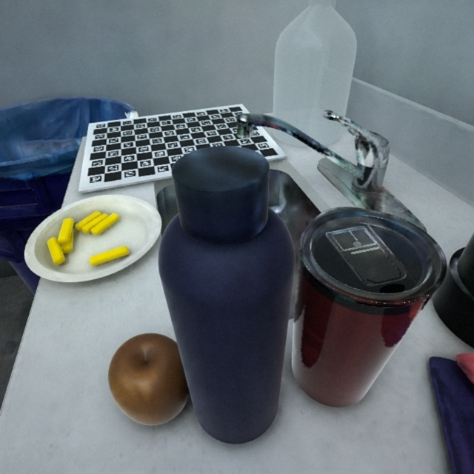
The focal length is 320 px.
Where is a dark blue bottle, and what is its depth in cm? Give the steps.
Pixel: (235, 368)
Opposite edges: (174, 331), (287, 322)
Span in pixels = sqrt((287 - 174)**2 + (331 - 322)**2) = 113 px
True span ~ 6.4 cm
Distance from the camera = focal length * true span / span in pixels = 320 * 6.4 / 113 = 18.1 cm
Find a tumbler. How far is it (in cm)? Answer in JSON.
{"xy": [346, 336], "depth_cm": 19.8}
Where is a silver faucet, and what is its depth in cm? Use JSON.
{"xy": [366, 179], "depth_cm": 48.4}
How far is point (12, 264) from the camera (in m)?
1.024
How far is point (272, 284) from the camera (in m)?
0.145
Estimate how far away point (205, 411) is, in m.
0.223
